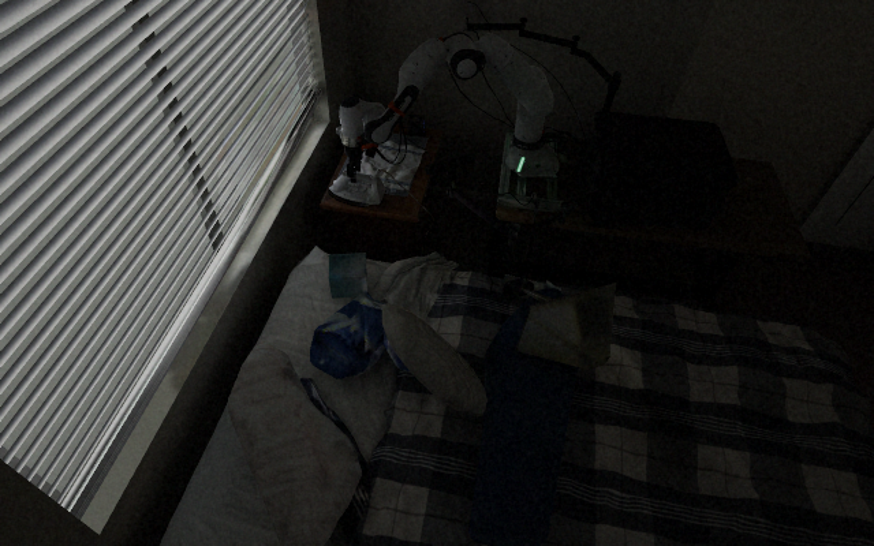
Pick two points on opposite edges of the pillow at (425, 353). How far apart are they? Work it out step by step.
Real size ≈ 40.2 cm
Edge pixels: (382, 310), (484, 412)
Size in the image = √((484 − 382)² + (412 − 310)²) = 144 px
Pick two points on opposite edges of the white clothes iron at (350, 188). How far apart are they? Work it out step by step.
Real size ≈ 24.7 cm
Edge pixels: (327, 190), (384, 187)
Size in the image = √((384 − 327)² + (190 − 187)²) = 57 px
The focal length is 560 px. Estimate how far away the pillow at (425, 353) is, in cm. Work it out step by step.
Depth = focal length × real size / size in the image = 560 × 40.2 / 144 = 156.3 cm
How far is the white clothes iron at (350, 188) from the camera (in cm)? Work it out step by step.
Depth = focal length × real size / size in the image = 560 × 24.7 / 57 = 242.7 cm
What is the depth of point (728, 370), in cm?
182.4
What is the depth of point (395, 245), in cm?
252.2
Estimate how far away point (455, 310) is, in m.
1.93
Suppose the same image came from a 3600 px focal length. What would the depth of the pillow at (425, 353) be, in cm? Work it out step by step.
Depth = focal length × real size / size in the image = 3600 × 40.2 / 144 = 1005.0 cm
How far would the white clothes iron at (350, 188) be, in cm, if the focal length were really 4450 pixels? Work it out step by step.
Depth = focal length × real size / size in the image = 4450 × 24.7 / 57 = 1928.3 cm
